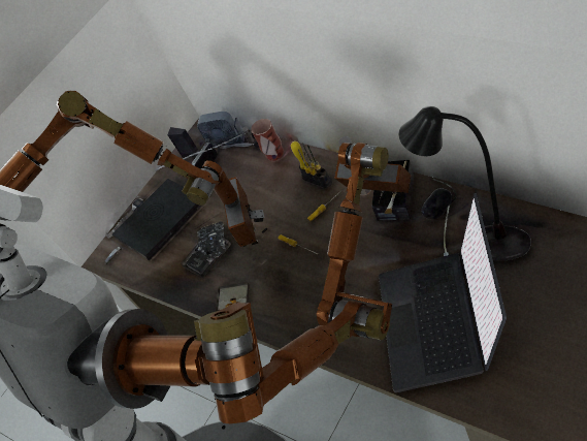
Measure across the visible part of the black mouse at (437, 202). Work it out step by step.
Physical size ≈ 9.3 cm
Endpoints: (426, 218), (447, 190)
Size in pixels = sqrt((447 - 426)^2 + (218 - 190)^2) = 35 px
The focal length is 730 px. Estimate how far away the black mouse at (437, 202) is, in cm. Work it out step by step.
Distance from the camera = focal length * physical size / size in pixels = 730 * 9.3 / 35 = 194.0 cm
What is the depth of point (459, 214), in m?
1.836
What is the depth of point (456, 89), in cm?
160.6
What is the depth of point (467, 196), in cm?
186.1
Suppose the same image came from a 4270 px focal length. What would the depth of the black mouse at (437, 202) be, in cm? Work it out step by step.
Distance from the camera = focal length * physical size / size in pixels = 4270 * 9.3 / 35 = 1134.6 cm
